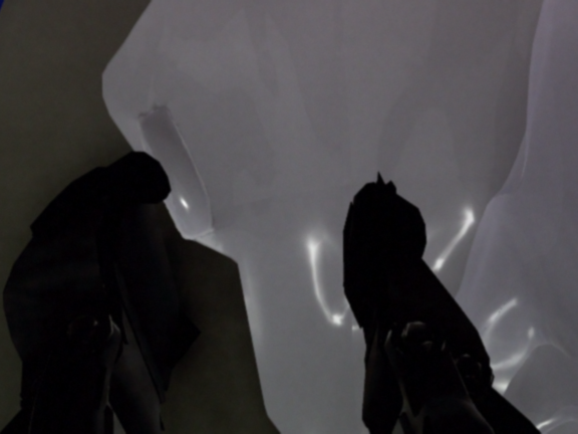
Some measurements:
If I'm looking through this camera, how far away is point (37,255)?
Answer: 7.9 cm
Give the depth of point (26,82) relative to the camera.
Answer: 12.1 cm
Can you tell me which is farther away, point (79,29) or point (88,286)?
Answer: point (79,29)
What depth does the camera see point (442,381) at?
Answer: 7.6 cm
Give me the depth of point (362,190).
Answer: 12.3 cm
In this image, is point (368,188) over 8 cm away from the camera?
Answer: yes
